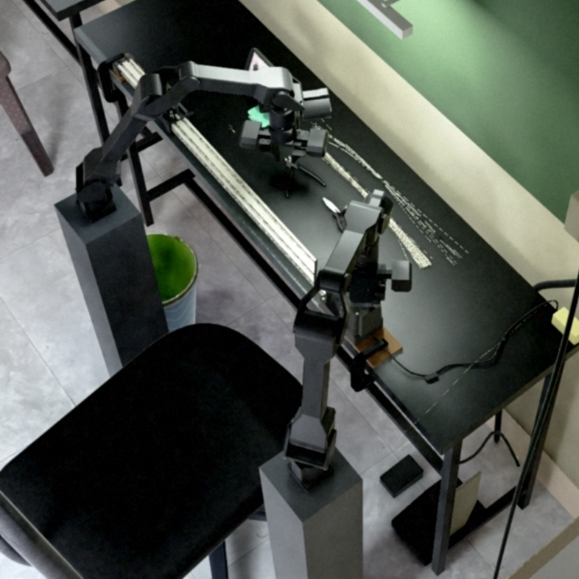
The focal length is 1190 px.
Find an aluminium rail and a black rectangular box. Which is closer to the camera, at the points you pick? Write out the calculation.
Aluminium rail: pixel (241, 192), depth: about 262.8 cm
Black rectangular box: pixel (412, 474), depth: about 307.1 cm
Compare the depths: 262.8 < 307.1
Closer to the camera: aluminium rail
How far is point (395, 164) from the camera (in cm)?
272.2
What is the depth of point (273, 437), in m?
2.66
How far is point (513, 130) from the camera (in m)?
2.36
